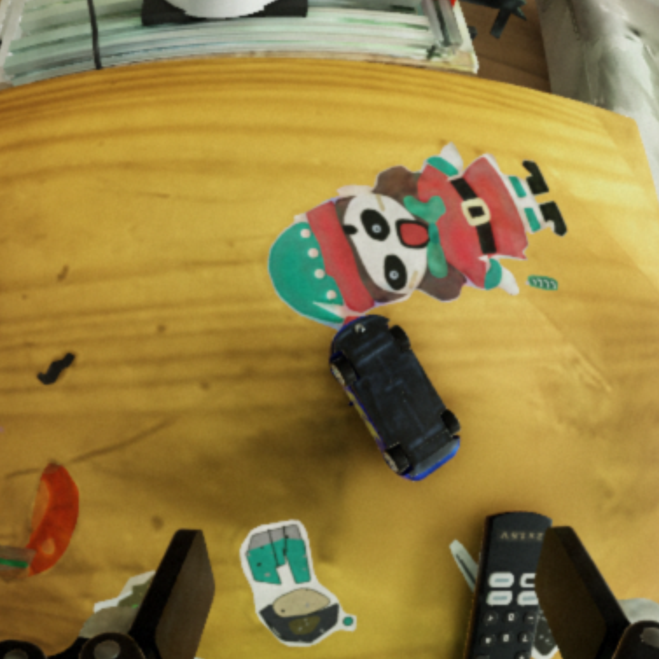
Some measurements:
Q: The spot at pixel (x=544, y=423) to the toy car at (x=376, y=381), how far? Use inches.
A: Estimated: 3.9 in.
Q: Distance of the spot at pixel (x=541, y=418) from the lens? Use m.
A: 0.230 m or so.
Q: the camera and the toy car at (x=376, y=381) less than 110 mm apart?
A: no
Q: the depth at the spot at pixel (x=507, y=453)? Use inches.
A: That's 8.8 in.
